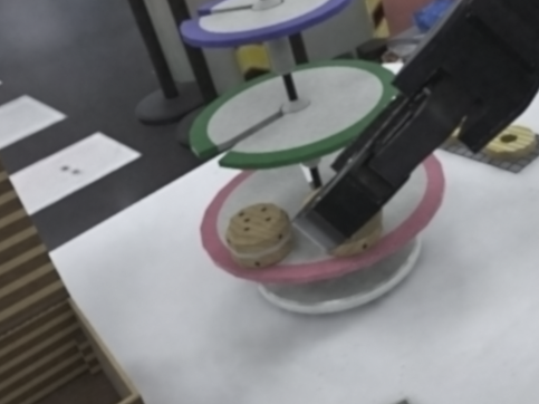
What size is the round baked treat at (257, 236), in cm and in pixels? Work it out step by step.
Actual size ≈ 5.2 cm
Edge pixels: (228, 246), (292, 225)
Size in pixels = √((292 - 228)² + (246 - 225)²) = 67 px
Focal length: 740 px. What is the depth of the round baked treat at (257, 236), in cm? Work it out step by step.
Distance from the camera = focal length × actual size / size in pixels = 740 × 5.2 / 67 = 57.4 cm
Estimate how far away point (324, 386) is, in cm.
54.6
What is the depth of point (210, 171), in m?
0.892
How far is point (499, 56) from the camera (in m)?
0.339
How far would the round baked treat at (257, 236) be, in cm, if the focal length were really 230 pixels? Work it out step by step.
Distance from the camera = focal length × actual size / size in pixels = 230 × 5.2 / 67 = 17.9 cm
